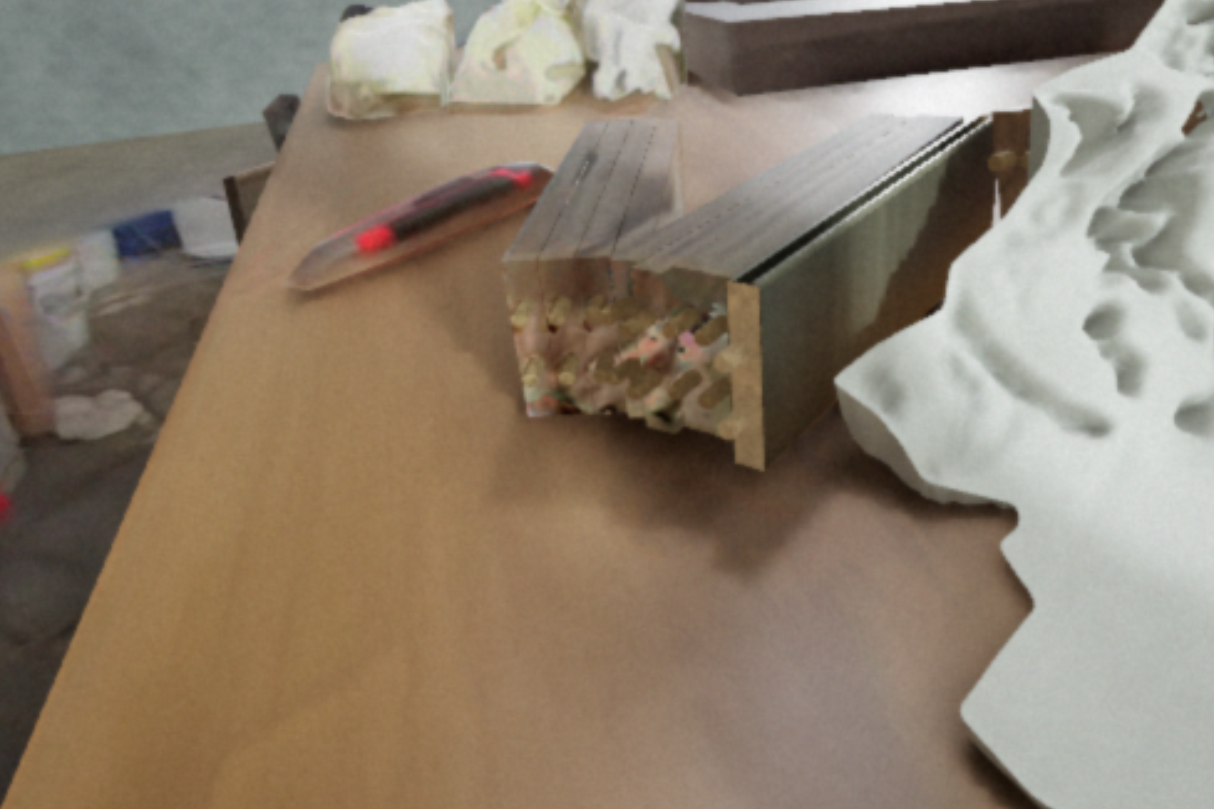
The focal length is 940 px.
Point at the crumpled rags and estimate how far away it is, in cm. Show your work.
Location: (607, 8)
Edge pixels: (476, 19), (684, 19)
Span in pixels = 684 - 476 = 208 px
Actual span: about 17.9 cm
Depth = focal length * actual span / span in pixels = 940 * 17.9 / 208 = 80.9 cm
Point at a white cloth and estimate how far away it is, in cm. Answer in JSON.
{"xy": [1168, 591], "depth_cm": 22.6}
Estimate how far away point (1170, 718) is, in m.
0.193
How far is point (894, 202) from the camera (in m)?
0.324
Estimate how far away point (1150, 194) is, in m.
0.296
